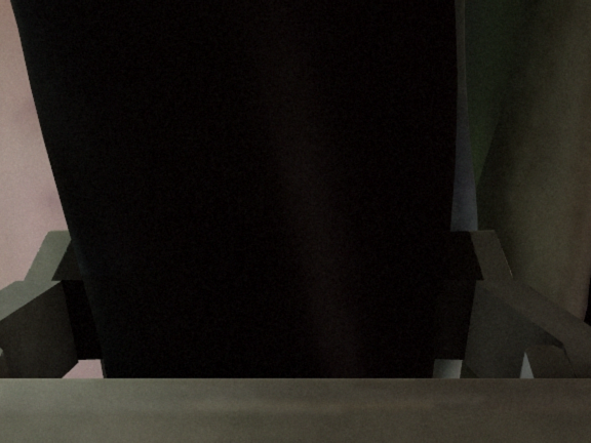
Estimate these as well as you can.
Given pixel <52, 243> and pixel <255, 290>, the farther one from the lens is pixel <52, 243>.
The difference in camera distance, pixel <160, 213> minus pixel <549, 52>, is -4.2 cm.
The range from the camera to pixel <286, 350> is 12.3 cm.
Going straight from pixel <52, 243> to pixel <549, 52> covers 9.9 cm.
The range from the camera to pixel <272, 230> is 11.2 cm.
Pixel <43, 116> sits 10.2 cm from the camera.
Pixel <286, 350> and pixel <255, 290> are 1.2 cm apart.
